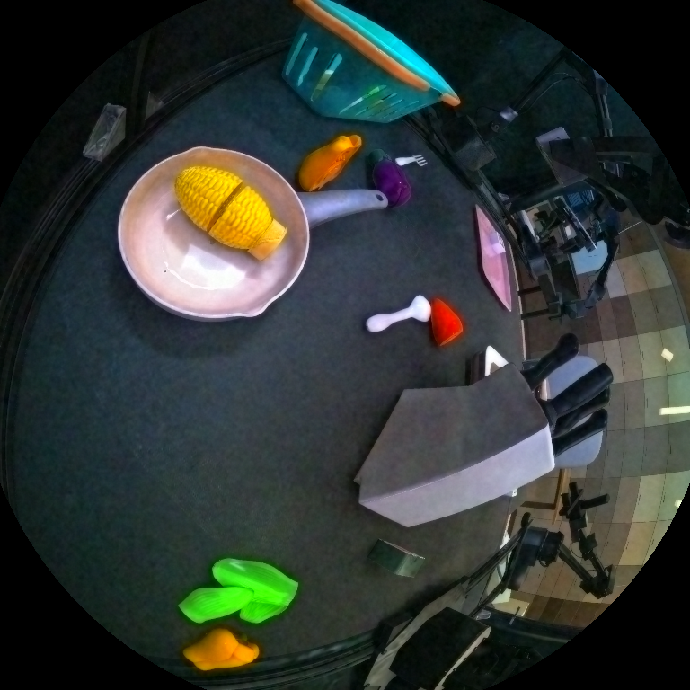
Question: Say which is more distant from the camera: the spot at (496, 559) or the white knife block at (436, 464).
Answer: The spot at (496, 559).

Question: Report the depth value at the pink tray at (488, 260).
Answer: About 44.2 cm.

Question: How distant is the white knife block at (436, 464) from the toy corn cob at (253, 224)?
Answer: About 18.2 cm.

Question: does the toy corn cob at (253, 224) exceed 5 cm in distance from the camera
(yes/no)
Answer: Yes.

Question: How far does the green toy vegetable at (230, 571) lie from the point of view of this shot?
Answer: About 10.9 cm.

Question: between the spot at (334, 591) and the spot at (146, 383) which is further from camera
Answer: The spot at (334, 591).

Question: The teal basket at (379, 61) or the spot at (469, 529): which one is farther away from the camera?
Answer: The spot at (469, 529).

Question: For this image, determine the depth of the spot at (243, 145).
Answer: About 16.3 cm.

